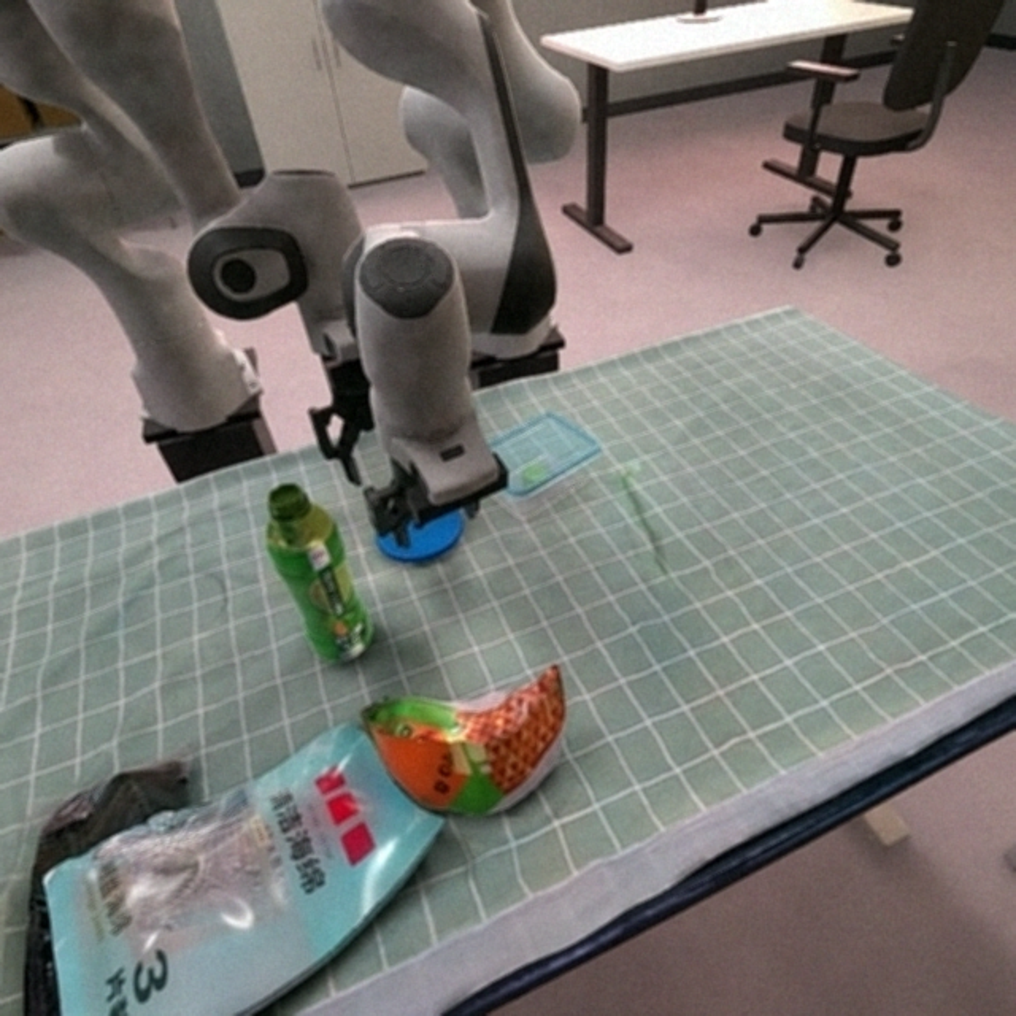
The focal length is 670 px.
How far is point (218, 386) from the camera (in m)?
0.999
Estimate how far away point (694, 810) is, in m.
0.560
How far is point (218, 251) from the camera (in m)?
0.633
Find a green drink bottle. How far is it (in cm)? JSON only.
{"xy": [337, 632], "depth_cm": 66.2}
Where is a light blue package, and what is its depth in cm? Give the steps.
Pixel: (267, 877)
Opposite edges: (197, 805), (288, 989)
Apparent size = sqrt((288 - 197)^2 + (989 - 805)^2) = 205 px
True size ≈ 16.4 cm
Depth = focal length * true size / apparent size = 670 * 16.4 / 205 = 53.6 cm
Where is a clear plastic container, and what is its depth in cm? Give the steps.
Pixel: (573, 483)
Opposite edges: (504, 507), (588, 478)
Apparent size = sqrt((588 - 504)^2 + (507 - 478)^2) = 89 px
True size ≈ 11.6 cm
Depth = focal length * true size / apparent size = 670 * 11.6 / 89 = 87.3 cm
